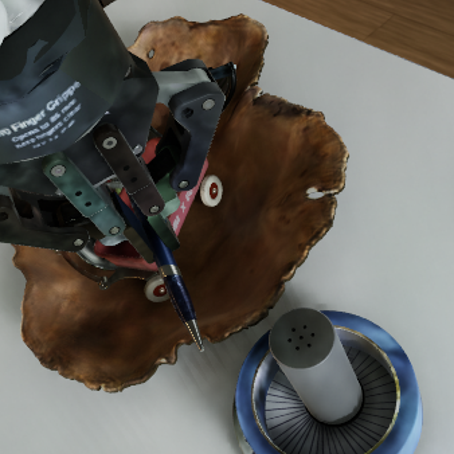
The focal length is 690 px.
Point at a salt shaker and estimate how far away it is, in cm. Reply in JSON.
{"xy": [339, 390], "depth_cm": 33.8}
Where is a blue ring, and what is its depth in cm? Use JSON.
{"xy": [407, 441], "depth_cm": 33.2}
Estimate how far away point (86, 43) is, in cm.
24.4
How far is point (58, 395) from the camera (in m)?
0.46
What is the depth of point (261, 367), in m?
0.38
